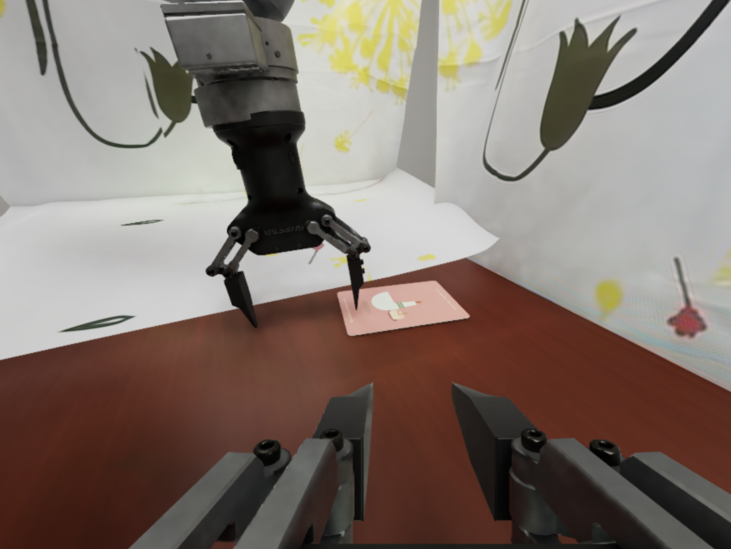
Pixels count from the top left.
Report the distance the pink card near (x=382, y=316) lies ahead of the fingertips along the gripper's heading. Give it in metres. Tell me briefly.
Close to 0.202 meters.
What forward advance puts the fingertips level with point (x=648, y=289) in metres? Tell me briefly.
About 0.146 meters along the axis.
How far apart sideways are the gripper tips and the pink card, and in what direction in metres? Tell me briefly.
Roughly 0.016 meters left for the pink card.
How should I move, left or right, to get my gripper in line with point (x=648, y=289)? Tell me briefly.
Hmm, right.
